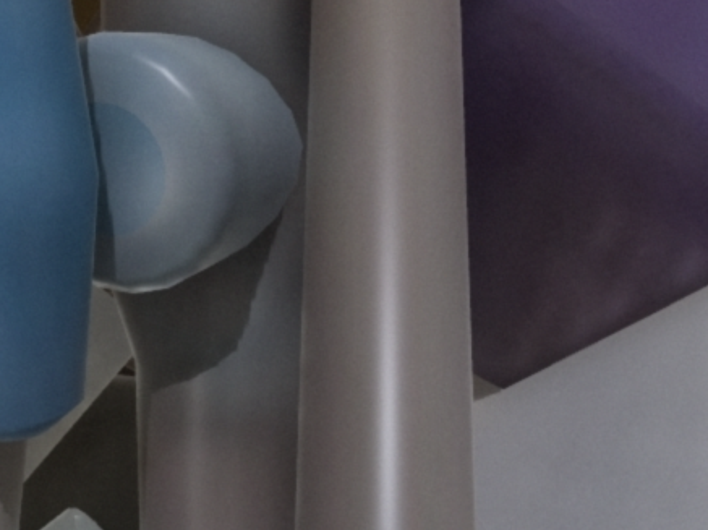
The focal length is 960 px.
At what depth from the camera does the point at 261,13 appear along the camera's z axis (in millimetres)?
134

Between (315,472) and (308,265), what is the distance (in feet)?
0.083

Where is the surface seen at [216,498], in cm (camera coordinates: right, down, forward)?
(-2.1, 3.6, 14.8)

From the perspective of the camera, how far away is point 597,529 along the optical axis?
161 millimetres

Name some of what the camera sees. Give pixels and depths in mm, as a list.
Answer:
- long brown pipe (368,172): 113 mm

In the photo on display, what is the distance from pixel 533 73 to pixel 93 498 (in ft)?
0.343

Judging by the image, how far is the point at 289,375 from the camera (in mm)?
150

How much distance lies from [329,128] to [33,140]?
0.113ft

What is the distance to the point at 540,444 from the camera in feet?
0.616

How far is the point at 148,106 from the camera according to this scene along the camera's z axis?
117mm

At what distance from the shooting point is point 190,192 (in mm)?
118

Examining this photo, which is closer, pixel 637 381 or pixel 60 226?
pixel 60 226

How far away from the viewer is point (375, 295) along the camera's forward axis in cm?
10.7

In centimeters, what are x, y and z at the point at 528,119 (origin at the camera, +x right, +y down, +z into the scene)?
(2.8, -2.3, 15.4)

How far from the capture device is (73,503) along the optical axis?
170 mm

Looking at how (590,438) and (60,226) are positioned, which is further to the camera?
(590,438)

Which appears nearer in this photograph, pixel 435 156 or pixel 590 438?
pixel 435 156
